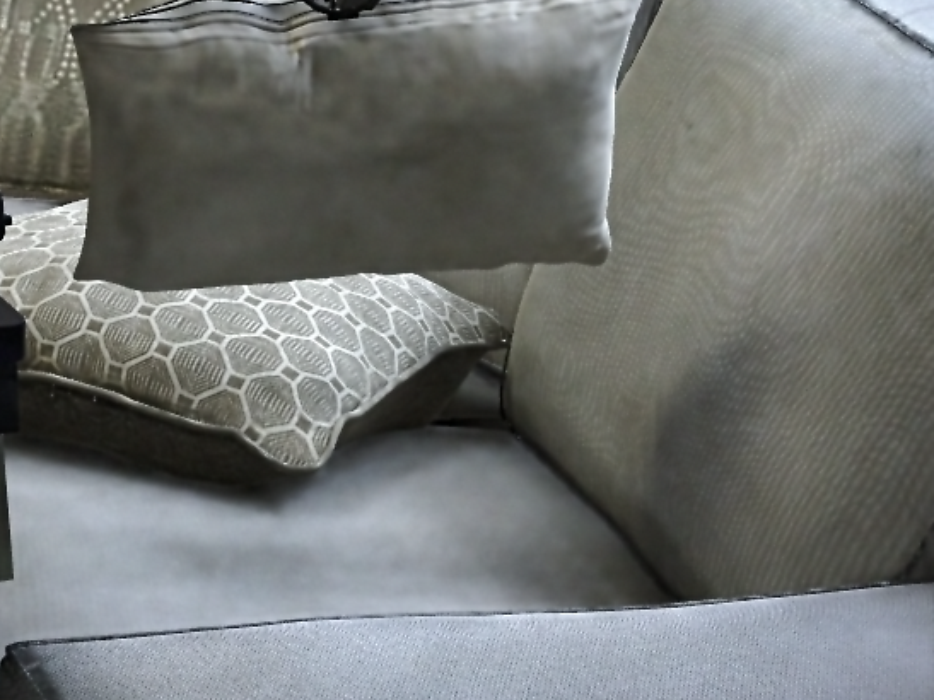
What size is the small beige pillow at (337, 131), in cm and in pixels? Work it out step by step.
True size: about 38.5 cm
Opposite edges: (90, 146), (614, 115)
Size in the image = sqrt((614 - 90)^2 + (146 - 115)^2) = 525 px
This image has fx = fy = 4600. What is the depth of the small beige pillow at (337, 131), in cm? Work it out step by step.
Depth = focal length * true size / size in the image = 4600 * 38.5 / 525 = 337.3 cm
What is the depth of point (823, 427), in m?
3.247
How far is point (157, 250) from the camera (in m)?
3.378
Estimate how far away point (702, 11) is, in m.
3.786
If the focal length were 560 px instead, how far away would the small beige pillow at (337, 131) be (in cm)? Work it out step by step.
Depth = focal length * true size / size in the image = 560 * 38.5 / 525 = 41.1 cm
